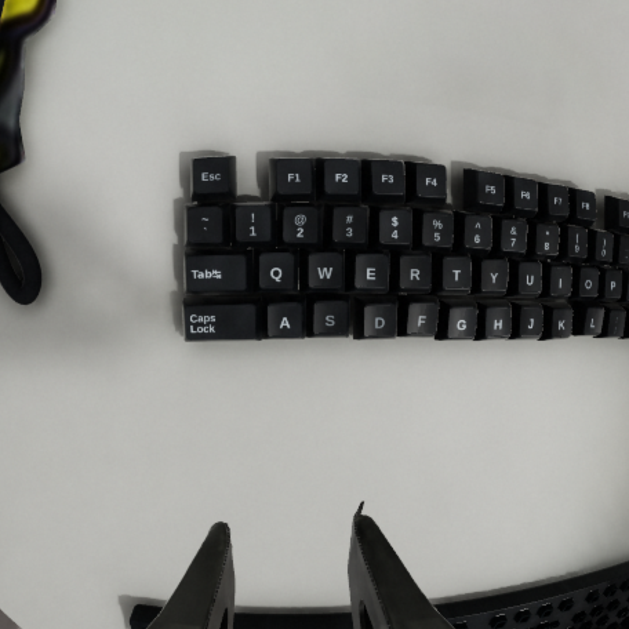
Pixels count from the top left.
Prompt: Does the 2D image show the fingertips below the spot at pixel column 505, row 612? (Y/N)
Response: N.

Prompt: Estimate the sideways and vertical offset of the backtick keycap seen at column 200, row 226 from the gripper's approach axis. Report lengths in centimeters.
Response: Left by 3.3 cm and up by 5.0 cm.

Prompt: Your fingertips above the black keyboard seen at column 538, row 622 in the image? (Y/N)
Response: Y.

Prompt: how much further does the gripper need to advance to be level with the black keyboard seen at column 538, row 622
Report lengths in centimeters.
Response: Around 3.7 cm.

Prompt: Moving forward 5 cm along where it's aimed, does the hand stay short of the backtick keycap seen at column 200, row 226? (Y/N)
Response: Y.

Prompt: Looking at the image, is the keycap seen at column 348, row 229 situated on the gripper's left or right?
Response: Right.

